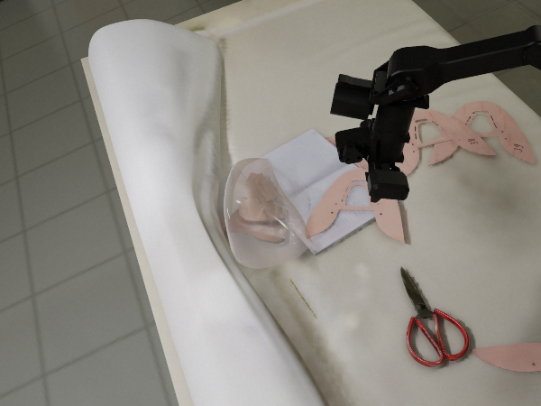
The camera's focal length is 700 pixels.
the spot at (87,61) depth (from camera) (meters):
2.01
sensor-to-red handled scissors near (419,305) distance (meters):
1.21
sensor-to-open notebook near (307,184) distance (meters):
1.47
depth at the spot at (208,28) (meters):
2.01
distance camera to the spot at (475,310) (meters):
1.19
straight-line distance the open notebook near (307,184) to the red handled scissors near (419,305) (meters):
0.39
deeper object, the spot at (338,128) vs the spot at (384,136):
spot at (338,128)
